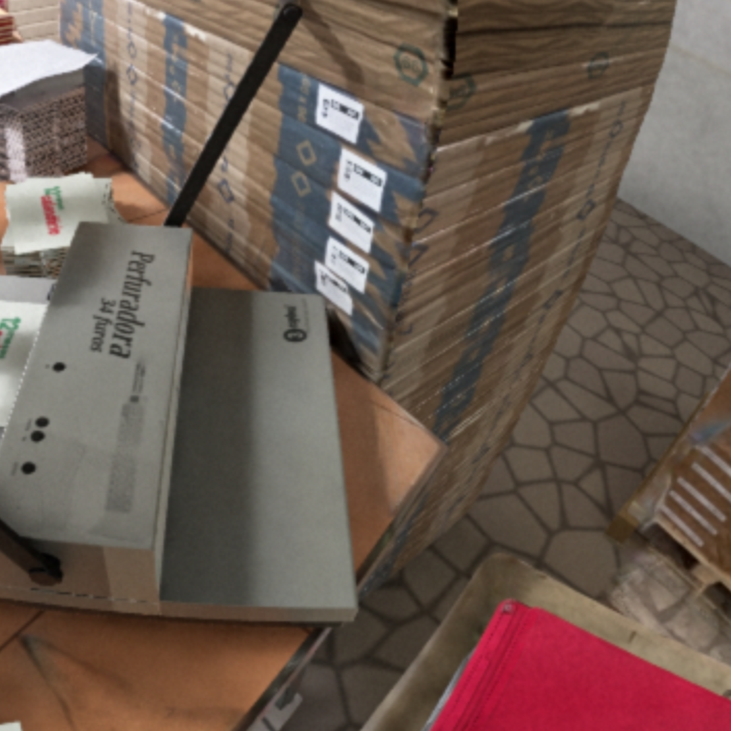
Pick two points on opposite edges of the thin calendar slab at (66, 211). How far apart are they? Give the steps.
True size ≈ 14.0 cm
Opposite edges: (10, 220), (103, 206)
Apparent size = sqrt((103 - 10)^2 + (220 - 206)^2) = 94 px
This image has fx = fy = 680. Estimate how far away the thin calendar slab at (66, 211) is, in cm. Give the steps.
Distance = focal length * true size / apparent size = 680 * 14.0 / 94 = 101.3 cm
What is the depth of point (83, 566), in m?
0.49
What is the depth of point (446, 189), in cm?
70.6
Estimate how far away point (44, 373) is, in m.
0.59
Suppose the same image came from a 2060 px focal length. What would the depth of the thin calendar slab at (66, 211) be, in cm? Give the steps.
Distance = focal length * true size / apparent size = 2060 * 14.0 / 94 = 306.8 cm
